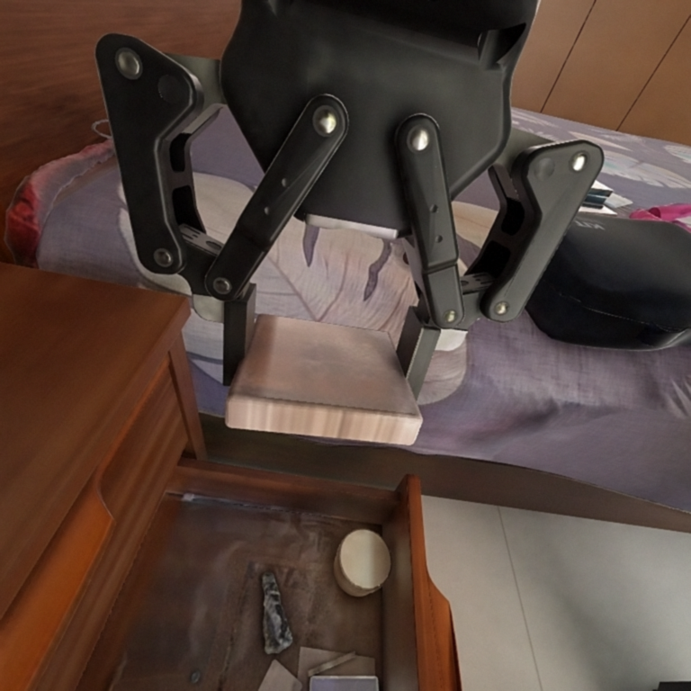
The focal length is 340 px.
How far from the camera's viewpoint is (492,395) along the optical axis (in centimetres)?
37.4

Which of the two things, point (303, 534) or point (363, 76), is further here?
point (303, 534)

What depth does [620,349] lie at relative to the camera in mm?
363

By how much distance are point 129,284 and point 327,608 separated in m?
0.44

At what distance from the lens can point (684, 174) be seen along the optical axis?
1.15 meters

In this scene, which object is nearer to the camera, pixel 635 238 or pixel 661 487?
pixel 635 238

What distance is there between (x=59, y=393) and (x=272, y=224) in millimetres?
217

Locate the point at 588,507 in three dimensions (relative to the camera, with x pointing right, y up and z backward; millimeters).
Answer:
(467, -310, -659)

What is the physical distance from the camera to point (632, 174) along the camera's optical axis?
1.00 m

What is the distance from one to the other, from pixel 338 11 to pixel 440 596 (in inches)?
17.37

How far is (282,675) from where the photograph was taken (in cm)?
37.4

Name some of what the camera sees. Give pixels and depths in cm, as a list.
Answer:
- thin flat rectangular sheet (313, 661): 38.7 cm
- crumpled foil packet (273, 621): 39.7 cm
- short round container (344, 586): 42.6 cm

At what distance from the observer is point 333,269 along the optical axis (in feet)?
1.19

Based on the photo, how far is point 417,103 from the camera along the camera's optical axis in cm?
9.4

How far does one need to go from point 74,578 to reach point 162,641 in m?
0.27

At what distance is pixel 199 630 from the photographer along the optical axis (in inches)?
15.36

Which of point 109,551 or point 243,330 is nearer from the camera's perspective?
point 243,330

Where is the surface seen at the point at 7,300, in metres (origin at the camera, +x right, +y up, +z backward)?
(-0.267, 0.036, -0.271)
